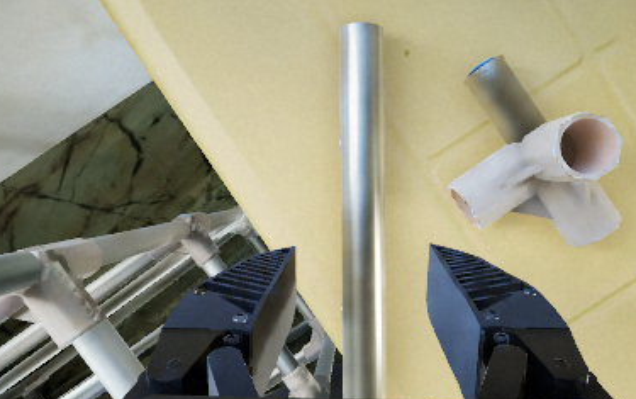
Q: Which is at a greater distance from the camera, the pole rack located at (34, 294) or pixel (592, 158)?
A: The pole rack located at (34, 294).
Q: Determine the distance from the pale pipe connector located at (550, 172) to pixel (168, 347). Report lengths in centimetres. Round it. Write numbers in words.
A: Fifteen centimetres.
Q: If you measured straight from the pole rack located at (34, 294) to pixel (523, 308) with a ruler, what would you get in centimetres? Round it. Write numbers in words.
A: Twenty-five centimetres.
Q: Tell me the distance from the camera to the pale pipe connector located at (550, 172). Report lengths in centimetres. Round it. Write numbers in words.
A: Eighteen centimetres.
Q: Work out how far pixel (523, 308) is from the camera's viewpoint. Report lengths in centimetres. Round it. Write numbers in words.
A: Twelve centimetres.
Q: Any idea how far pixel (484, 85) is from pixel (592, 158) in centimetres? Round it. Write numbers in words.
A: Six centimetres.
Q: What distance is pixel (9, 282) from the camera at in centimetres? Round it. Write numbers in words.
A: Twenty-four centimetres.
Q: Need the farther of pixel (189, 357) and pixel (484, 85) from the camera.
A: Pixel (484, 85).
